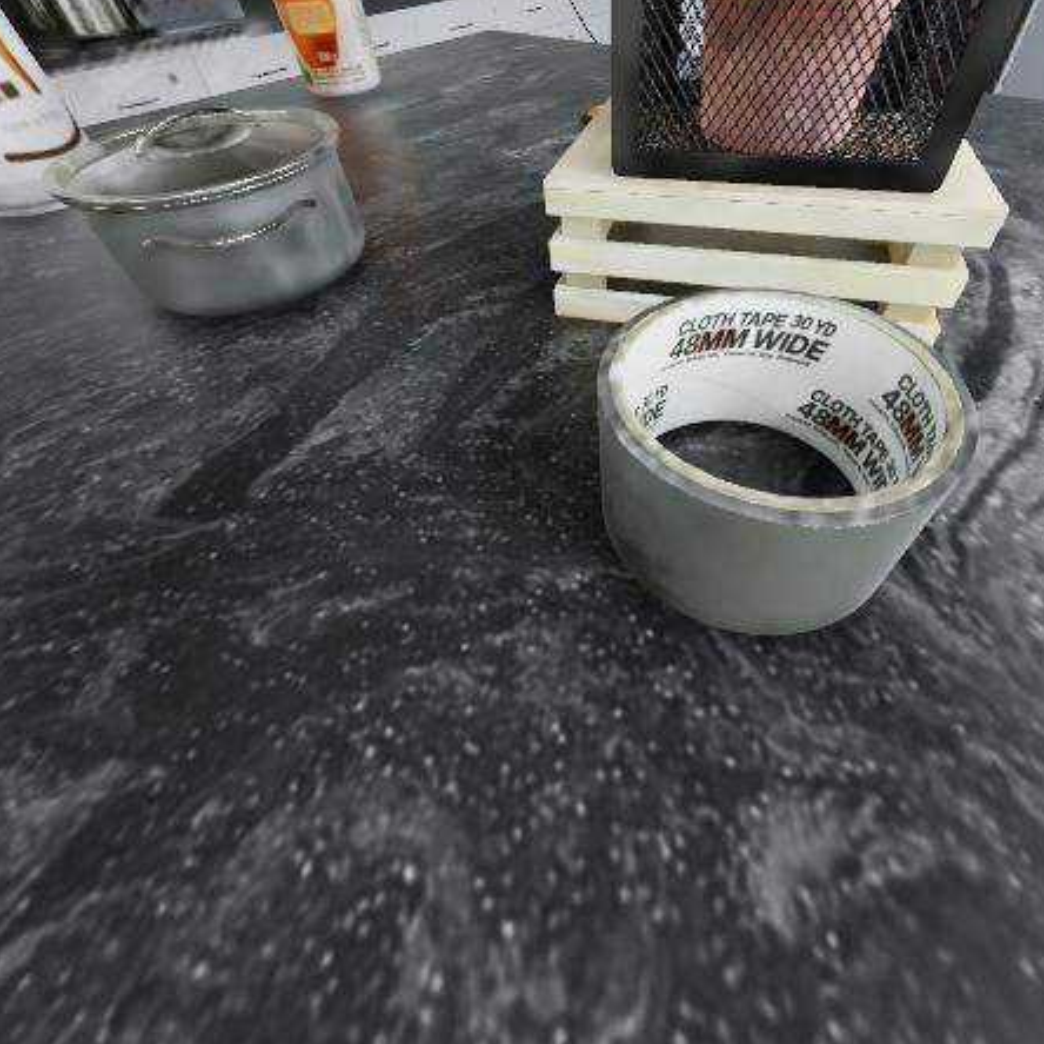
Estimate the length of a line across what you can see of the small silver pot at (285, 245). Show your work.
Real size ≈ 5.2 cm
Opposite edges: (206, 195), (231, 314)
Size in pixels = √((231 - 206)² + (314 - 195)²) = 122 px
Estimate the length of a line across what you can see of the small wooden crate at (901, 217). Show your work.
Real size ≈ 15.0 cm
Opposite edges: (545, 202), (963, 248)
Size in pixels = √((963 - 545)² + (248 - 202)²) = 421 px
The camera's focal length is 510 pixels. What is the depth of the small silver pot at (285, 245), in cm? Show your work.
Distance from the camera = focal length × real size / size in pixels = 510 × 5.2 / 122 = 21.7 cm
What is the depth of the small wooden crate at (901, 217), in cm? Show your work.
Distance from the camera = focal length × real size / size in pixels = 510 × 15.0 / 421 = 18.2 cm
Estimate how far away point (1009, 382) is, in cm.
19.6
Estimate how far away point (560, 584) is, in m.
0.147
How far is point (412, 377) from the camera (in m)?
0.211
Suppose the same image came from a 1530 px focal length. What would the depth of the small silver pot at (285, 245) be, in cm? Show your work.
Distance from the camera = focal length × real size / size in pixels = 1530 × 5.2 / 122 = 65.2 cm
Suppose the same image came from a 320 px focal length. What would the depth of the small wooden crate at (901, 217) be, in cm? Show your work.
Distance from the camera = focal length × real size / size in pixels = 320 × 15.0 / 421 = 11.4 cm
